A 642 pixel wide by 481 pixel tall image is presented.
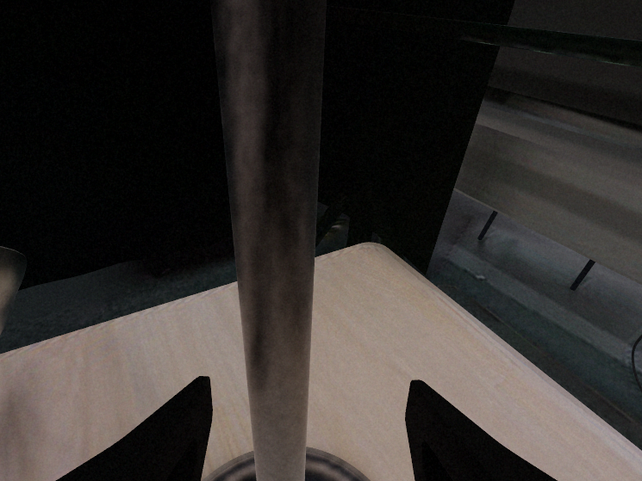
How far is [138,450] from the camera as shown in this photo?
2.55 inches

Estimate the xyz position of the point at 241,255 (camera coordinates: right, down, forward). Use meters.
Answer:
(-0.016, 0.003, 0.077)

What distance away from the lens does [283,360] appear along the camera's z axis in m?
0.091

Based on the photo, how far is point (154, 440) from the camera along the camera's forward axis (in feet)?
0.223

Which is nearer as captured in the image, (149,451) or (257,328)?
(149,451)

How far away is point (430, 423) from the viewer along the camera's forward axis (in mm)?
86

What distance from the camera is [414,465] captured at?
0.097 m

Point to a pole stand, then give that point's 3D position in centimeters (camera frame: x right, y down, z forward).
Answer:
(269, 48), at (-0.7, -2.7, 5.4)

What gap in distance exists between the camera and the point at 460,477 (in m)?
0.072

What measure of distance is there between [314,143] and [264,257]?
24 millimetres

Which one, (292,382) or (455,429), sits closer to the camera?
(455,429)

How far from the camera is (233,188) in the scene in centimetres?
7.0

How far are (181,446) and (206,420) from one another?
0.020 m

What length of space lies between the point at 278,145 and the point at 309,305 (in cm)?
4.0

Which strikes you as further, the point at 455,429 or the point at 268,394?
the point at 268,394

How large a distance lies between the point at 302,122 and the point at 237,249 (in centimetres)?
2.9

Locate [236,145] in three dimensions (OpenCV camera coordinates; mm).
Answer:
(-14, -16, 64)

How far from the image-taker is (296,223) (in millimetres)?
72
